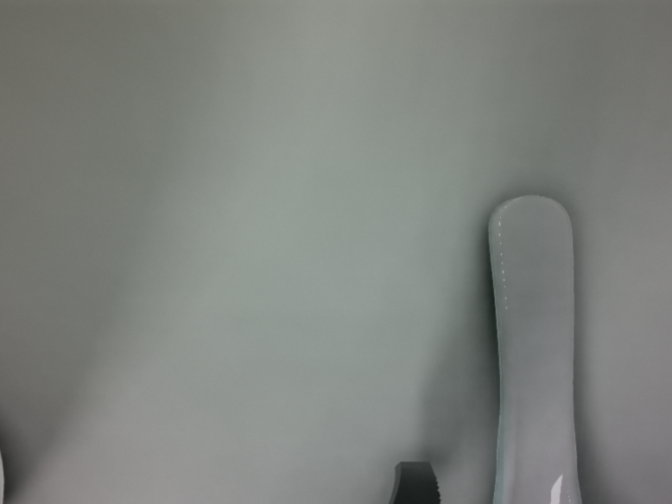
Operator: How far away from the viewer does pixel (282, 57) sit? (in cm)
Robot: 11.4
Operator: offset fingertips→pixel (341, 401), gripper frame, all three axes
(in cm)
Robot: 4.9 to the left, 1.6 up, 1.2 forward
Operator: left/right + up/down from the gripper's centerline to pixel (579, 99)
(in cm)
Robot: 0.0 to the right, 8.1 up
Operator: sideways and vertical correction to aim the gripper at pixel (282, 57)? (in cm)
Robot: 6.1 to the left, 8.9 up
